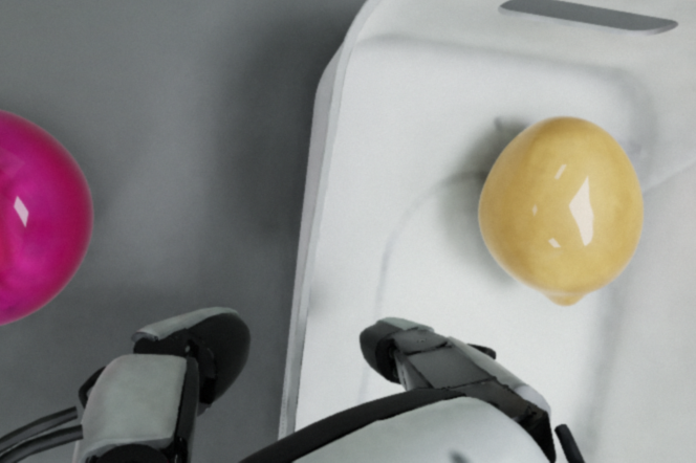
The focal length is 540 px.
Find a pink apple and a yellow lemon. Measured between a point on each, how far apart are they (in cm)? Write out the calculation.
Pink apple: at (26, 220), depth ≈ 17.4 cm
Yellow lemon: at (542, 208), depth ≈ 22.0 cm
Gap across the image ≈ 18.8 cm
Depth gap = 22.0 - 17.4 = 4.6 cm
Distance = √(gap across the image² + depth gap²) = √(18.8² + 4.6²) = 19.4 cm
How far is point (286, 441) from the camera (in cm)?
11.0
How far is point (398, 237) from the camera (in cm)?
26.8
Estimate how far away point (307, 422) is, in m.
0.276
